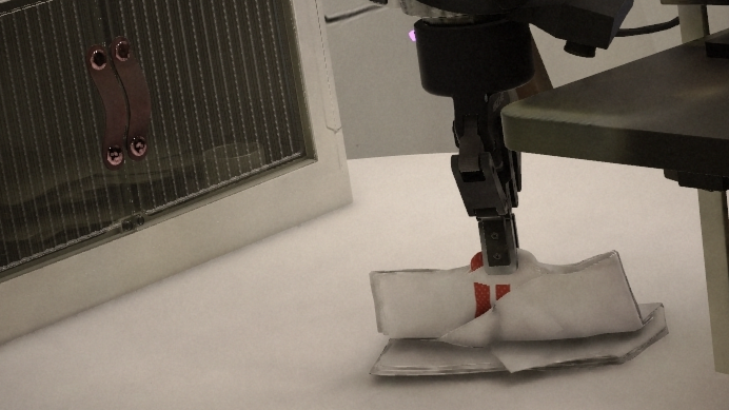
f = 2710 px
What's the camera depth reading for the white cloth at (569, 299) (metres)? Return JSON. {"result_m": 1.81}
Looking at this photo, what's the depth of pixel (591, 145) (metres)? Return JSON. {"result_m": 1.36}
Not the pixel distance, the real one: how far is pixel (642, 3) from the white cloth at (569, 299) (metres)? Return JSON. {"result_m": 1.17}
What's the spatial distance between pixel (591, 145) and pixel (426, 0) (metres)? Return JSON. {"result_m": 0.38}
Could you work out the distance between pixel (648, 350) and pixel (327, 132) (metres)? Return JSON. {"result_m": 0.51}
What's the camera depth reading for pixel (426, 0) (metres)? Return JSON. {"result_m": 1.72}
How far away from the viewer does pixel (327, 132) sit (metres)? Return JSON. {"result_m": 2.25}
